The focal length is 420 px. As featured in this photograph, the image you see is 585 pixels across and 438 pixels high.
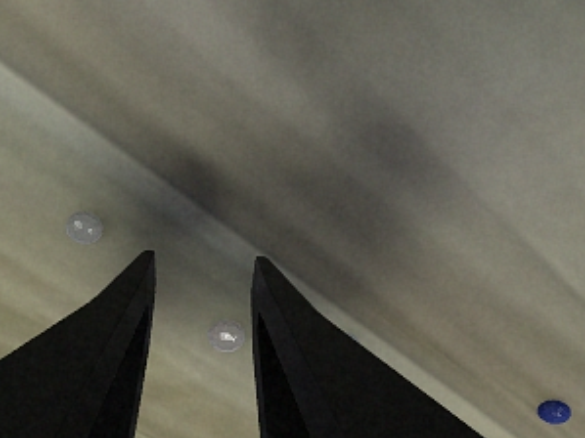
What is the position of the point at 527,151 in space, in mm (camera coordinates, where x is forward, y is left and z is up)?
(137, -60, 19)

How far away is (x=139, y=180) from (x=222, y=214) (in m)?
0.03

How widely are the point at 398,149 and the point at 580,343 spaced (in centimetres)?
11.3

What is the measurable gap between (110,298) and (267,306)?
0.111 ft

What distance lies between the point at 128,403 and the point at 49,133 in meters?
0.08

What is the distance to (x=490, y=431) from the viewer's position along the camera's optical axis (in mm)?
220

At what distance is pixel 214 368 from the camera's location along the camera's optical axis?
176 millimetres

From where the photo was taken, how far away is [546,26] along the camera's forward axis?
11.8 centimetres

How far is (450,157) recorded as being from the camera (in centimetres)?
13.5

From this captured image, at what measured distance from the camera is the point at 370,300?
164 mm

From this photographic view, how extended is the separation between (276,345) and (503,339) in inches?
4.97

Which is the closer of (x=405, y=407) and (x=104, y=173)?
(x=405, y=407)

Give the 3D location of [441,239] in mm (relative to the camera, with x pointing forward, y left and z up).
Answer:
(152, -43, -6)

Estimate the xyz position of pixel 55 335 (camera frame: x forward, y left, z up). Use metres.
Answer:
(0.060, 0.038, -0.019)

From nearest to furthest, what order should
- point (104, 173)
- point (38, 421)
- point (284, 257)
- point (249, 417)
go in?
point (38, 421) → point (104, 173) → point (284, 257) → point (249, 417)

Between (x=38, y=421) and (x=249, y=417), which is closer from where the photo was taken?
(x=38, y=421)

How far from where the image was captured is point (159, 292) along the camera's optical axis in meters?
0.15

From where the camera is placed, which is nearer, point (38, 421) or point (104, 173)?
point (38, 421)

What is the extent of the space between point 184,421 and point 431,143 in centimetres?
15.9

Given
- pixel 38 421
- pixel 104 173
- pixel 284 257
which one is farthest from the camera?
pixel 284 257

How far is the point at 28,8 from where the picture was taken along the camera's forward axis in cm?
9.0

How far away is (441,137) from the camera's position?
130 millimetres

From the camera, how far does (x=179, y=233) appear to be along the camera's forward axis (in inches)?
5.31
